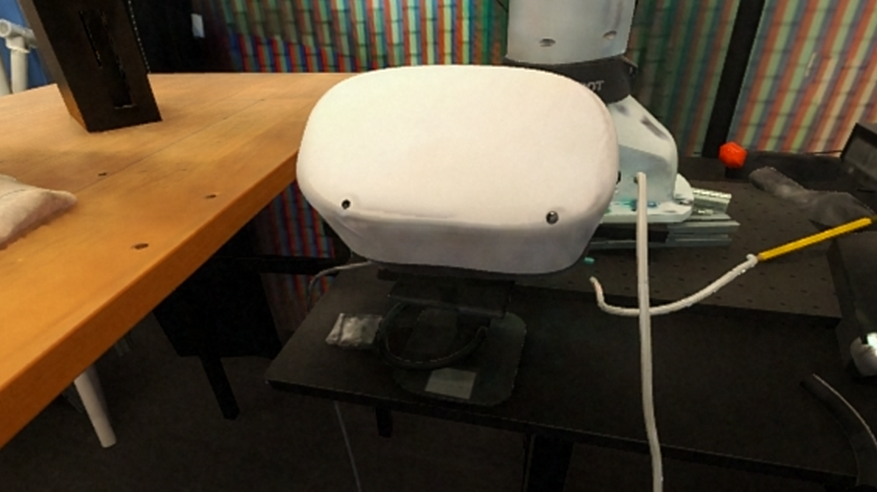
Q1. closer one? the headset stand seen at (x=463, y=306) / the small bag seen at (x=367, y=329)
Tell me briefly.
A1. Closer: the headset stand

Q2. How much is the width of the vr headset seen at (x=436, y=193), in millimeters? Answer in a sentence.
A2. I'd estimate 156 mm.

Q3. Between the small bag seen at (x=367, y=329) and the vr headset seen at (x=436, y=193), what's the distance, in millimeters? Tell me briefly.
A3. Close to 201 mm.

